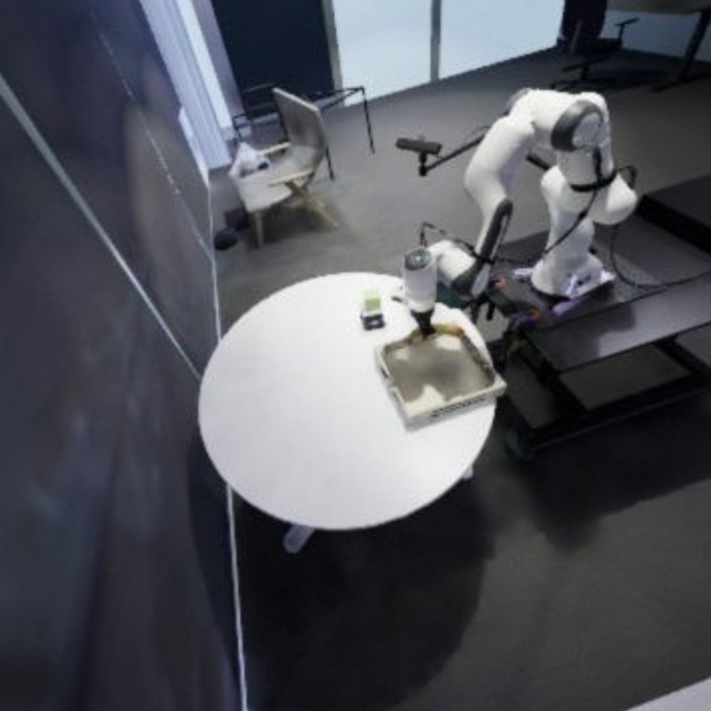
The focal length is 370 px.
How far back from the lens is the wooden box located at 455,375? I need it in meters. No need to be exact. 1.2 meters.
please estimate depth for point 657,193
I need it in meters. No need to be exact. 1.5 meters.
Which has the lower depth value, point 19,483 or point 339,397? Point 19,483.
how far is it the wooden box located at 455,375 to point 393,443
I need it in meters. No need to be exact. 0.3 meters.
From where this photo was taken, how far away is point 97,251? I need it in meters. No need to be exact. 1.1 meters.
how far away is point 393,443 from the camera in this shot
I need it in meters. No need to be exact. 1.1 meters.
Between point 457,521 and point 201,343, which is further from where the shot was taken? Point 201,343.
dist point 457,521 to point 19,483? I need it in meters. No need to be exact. 1.5 meters.
